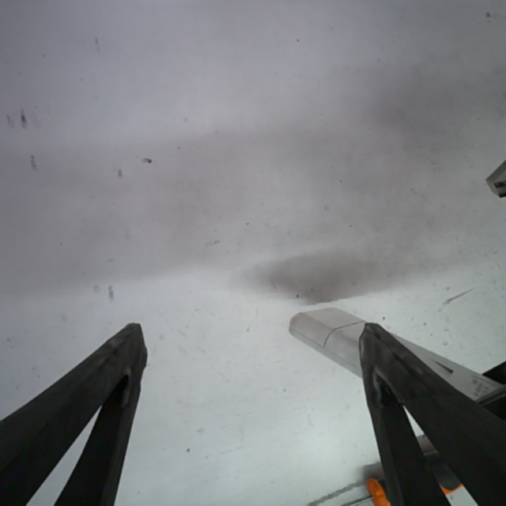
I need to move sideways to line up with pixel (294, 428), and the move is 3.2 centimeters to the right.
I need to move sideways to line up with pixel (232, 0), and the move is 1.9 centimeters to the left.
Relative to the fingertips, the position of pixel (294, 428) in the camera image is lower.
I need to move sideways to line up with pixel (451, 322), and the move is 17.8 centimeters to the right.
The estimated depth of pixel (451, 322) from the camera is 26.4 centimeters.
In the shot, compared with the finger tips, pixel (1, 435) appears lower.
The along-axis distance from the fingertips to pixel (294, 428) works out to 4.8 centimeters.
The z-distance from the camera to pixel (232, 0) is 27.9 centimeters.
